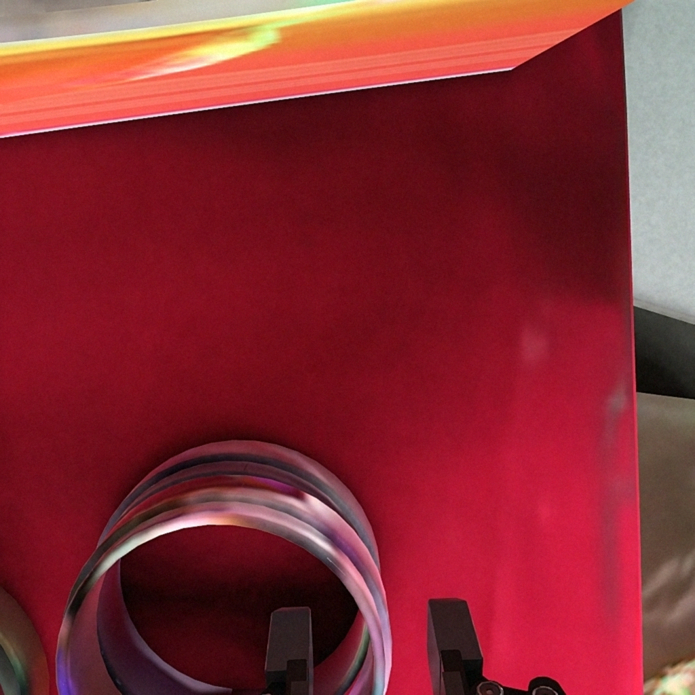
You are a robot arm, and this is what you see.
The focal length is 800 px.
Distance between the metal ring at (193,499) and point (468,372) please
=> 3.1 in
Point (248,506) from point (241,307), distance?
=> 2.2 in
Is point (130,214) less than 20 in out from the lens?
=> yes
Is the metal ring at (193,499) more in the foreground than point (3,22)?
=> no
Determine the distance from point (3,22) to point (369,164).
=> 4.4 in
Between point (130,214) and point (598,173), how far is it?
=> 4.6 in
Estimate the camera's range to point (369,164).
=> 7.9 in
